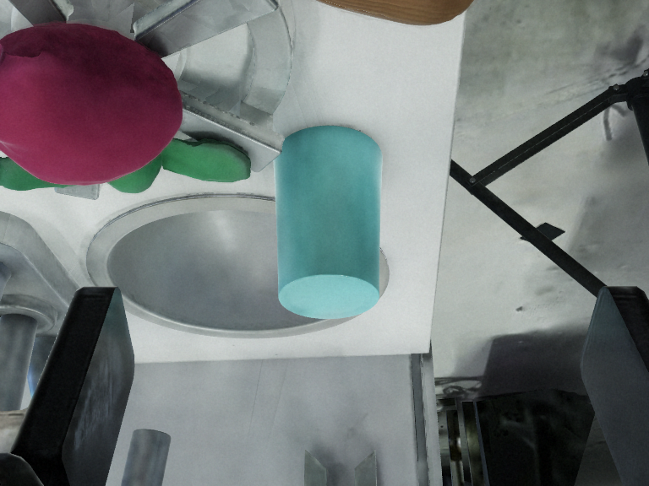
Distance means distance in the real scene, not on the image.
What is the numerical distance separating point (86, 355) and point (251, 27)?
15.7cm

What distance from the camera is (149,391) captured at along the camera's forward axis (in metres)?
0.523

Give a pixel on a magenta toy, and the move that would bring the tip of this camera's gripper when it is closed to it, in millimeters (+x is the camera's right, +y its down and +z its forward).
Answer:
[58,92], offset (-73, -46, 45)

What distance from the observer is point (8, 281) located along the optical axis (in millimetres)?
392

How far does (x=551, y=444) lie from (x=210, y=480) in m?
1.580

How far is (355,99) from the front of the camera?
295 millimetres

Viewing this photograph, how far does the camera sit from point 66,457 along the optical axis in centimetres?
10.5

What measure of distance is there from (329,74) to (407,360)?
0.927 ft

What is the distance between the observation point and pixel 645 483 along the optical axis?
11.6cm

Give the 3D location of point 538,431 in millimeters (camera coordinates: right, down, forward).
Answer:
(534, 471, 1889)

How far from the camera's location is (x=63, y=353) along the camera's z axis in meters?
0.118

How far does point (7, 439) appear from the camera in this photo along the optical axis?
108 millimetres

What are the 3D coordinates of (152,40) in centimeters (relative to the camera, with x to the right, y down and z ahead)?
(-5.3, -6.3, 23.4)

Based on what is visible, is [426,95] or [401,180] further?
[401,180]

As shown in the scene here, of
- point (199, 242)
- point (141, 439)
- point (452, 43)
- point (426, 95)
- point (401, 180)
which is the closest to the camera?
point (452, 43)

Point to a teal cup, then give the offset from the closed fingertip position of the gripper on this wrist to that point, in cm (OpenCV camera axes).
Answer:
[315, 240], offset (-0.9, -0.8, 13.5)

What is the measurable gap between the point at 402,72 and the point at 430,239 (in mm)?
124

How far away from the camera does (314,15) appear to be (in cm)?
25.8

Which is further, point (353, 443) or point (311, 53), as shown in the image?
point (353, 443)
